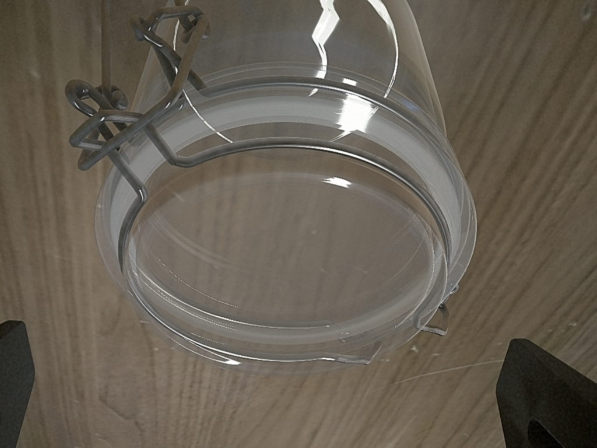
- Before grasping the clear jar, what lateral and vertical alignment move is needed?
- right 13 mm and up 25 mm
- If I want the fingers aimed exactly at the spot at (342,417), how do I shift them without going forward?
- right 33 mm and down 195 mm
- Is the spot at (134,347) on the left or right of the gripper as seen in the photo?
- left
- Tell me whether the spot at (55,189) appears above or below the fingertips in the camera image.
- above
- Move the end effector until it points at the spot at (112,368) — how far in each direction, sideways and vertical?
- left 86 mm and down 143 mm
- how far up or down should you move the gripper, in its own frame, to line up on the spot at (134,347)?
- down 125 mm
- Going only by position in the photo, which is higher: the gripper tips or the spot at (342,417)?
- the gripper tips
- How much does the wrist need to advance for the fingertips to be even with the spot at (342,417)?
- 154 mm
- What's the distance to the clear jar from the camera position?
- 111 mm
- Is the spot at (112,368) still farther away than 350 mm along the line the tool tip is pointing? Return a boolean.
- false
